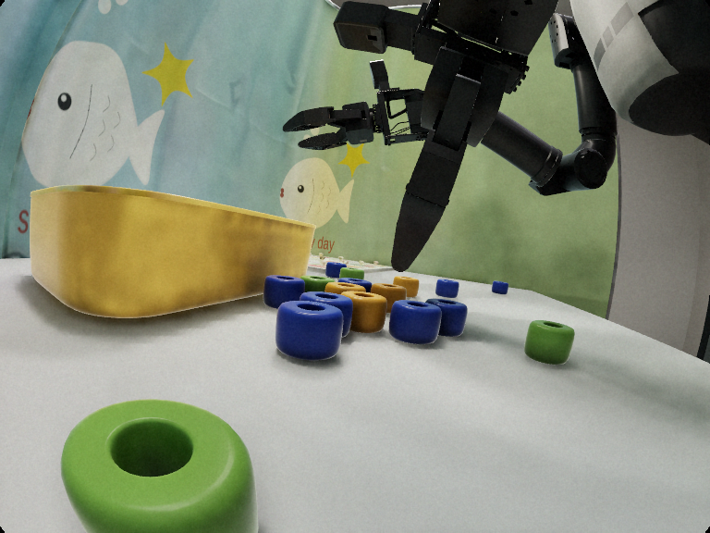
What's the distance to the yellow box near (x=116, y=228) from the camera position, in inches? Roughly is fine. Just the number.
4
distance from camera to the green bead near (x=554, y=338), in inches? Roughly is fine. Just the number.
5
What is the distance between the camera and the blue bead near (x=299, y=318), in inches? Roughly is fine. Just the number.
4
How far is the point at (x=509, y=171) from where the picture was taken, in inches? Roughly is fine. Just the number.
24
